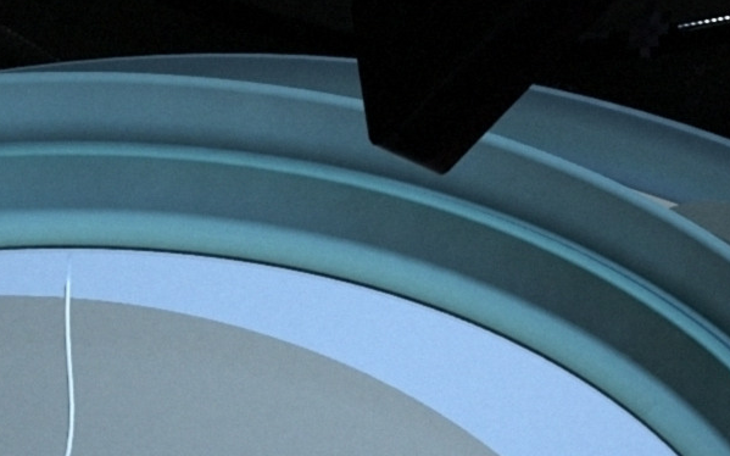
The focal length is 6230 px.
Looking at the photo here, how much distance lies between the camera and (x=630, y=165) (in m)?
0.822

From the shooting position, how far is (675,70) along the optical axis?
3.338ft

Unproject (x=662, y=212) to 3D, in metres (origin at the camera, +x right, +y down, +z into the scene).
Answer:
(0.037, -0.002, 0.772)

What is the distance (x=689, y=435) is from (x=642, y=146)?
0.078m

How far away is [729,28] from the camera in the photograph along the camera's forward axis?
3.358ft

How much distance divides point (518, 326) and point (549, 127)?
0.058 m

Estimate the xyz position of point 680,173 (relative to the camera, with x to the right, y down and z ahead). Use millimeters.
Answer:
(42, -7, 821)

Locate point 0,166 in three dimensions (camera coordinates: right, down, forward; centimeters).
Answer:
(-4.7, -0.8, 79.7)

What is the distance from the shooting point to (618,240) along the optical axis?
77.5cm

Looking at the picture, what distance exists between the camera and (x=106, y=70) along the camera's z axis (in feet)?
2.749

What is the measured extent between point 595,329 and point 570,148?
0.191 ft

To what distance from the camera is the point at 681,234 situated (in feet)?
2.524

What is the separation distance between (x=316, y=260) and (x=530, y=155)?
0.100 feet

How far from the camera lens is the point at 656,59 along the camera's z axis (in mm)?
1020

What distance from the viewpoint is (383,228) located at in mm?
788

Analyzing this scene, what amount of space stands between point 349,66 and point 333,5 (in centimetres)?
18.8

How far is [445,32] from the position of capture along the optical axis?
1.831ft
